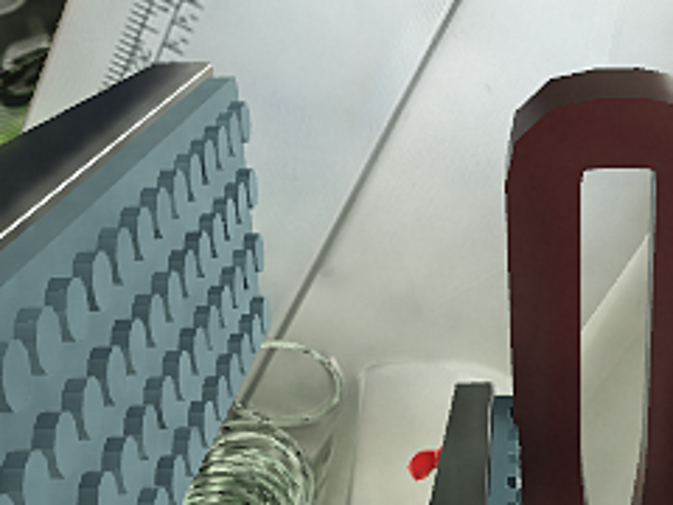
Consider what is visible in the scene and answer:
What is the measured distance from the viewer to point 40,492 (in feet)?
0.206

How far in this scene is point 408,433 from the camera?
1.803 feet

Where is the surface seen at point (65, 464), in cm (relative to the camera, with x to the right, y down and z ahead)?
(-1.2, 1.0, 6.6)

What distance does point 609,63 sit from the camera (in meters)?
0.506

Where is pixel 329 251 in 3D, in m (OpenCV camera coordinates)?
(-0.002, 0.000, 0.564)

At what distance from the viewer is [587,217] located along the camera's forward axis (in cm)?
54.1

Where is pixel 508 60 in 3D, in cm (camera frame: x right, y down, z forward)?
(6.4, -7.1, 51.1)

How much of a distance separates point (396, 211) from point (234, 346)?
17.66 inches

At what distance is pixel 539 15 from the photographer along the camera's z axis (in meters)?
0.500

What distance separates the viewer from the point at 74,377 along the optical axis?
0.071m

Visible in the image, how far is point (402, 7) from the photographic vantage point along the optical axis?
0.506 meters

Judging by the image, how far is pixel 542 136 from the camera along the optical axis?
14.0cm

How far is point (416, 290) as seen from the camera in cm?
56.8
